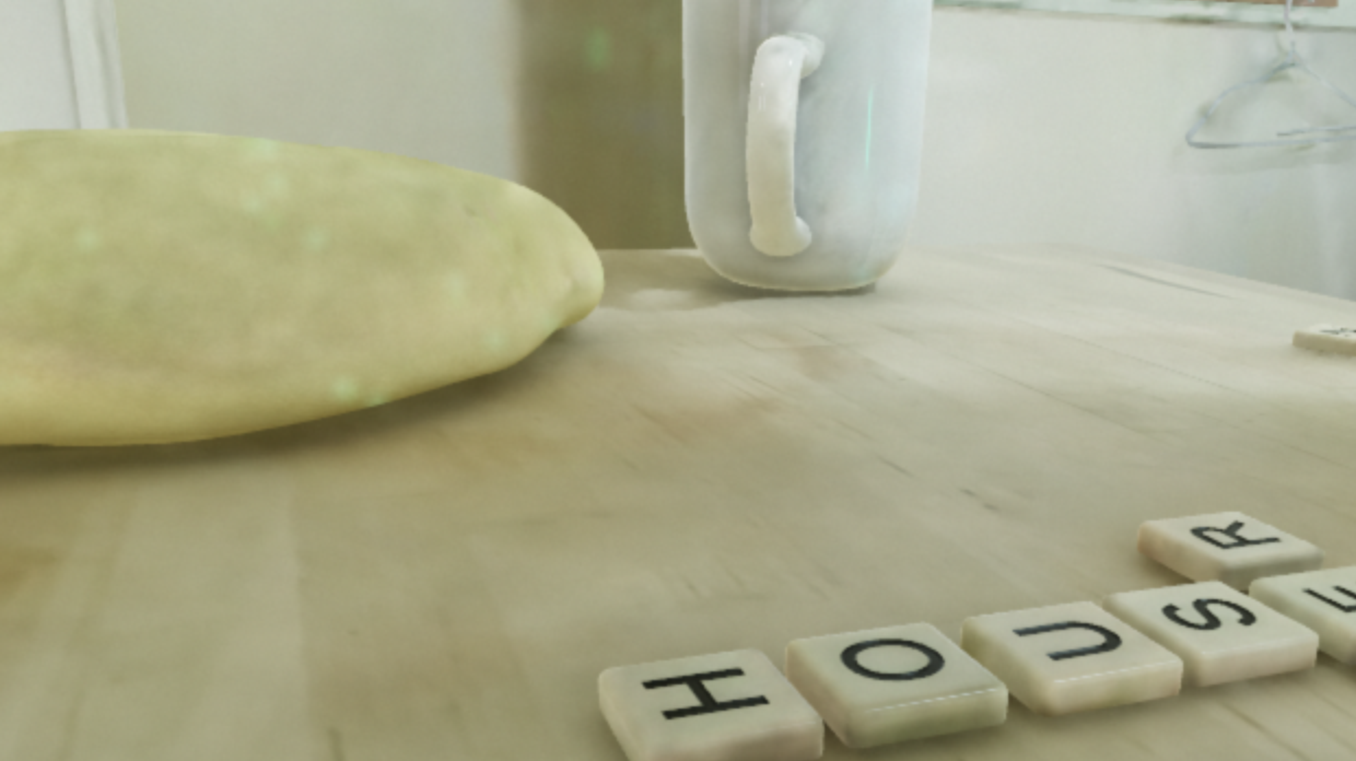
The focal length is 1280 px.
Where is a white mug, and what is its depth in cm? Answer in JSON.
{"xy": [788, 173], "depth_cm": 36.6}
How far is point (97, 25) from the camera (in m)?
1.43
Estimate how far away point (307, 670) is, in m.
0.15
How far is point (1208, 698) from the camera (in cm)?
14.7
